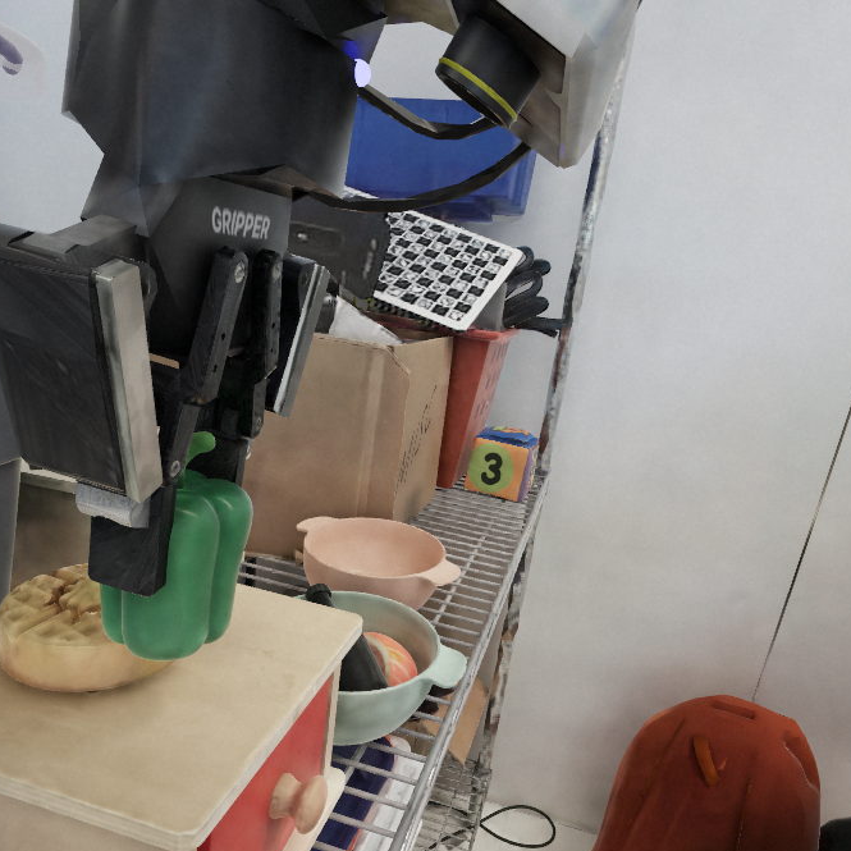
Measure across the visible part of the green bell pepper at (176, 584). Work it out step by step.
Actual size ~ 6.3 cm
Opposite edges: (133, 655), (238, 486)
Apparent size = sqrt((238 - 133)**2 + (655 - 486)**2) = 199 px
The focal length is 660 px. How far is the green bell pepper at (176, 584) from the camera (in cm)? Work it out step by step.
Depth = focal length * actual size / apparent size = 660 * 6.3 / 199 = 20.9 cm
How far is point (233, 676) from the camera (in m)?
0.28
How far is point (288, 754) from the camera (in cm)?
29.3
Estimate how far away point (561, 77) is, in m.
0.13
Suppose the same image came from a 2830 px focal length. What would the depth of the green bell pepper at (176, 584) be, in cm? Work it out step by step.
Depth = focal length * actual size / apparent size = 2830 * 6.3 / 199 = 89.6 cm
